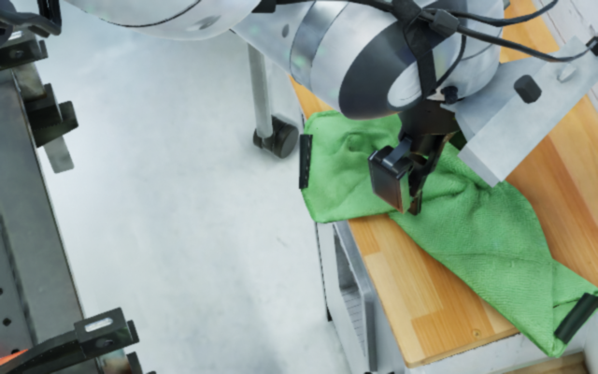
<question>the depth at the spot at 2,11?</question>
<answer>0.554 meters</answer>
<question>For this image, determine the depth of the caster wheel at 284,143.</question>
<answer>1.832 meters</answer>
<question>Depth to the spot at 71,325, please.</question>
<answer>0.917 meters</answer>
<question>how far away is the caster wheel at 284,143 from the spot at 529,349</question>
<answer>0.774 meters</answer>
<question>For this photo, is the spot at 32,207 or the spot at 143,93 closer to the camera?</question>
<answer>the spot at 32,207</answer>
<question>Would the spot at 529,349 be farther from the viewpoint than the spot at 331,48?</question>
<answer>yes</answer>
